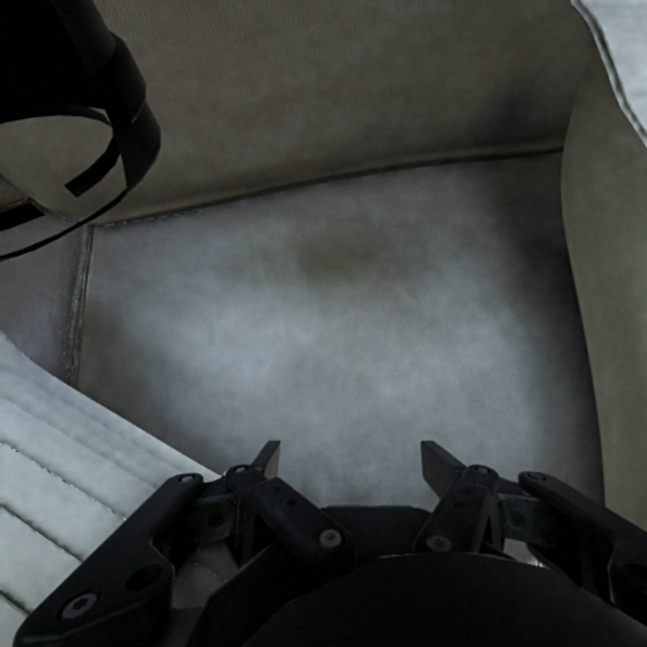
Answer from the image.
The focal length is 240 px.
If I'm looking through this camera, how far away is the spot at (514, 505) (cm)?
8.7 cm

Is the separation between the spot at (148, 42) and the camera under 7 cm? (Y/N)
N

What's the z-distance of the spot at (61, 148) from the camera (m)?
0.184 m

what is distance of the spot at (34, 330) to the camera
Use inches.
9.7 in

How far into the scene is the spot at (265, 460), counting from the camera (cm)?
11.2 cm

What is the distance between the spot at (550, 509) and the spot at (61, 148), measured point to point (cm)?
36.1 cm

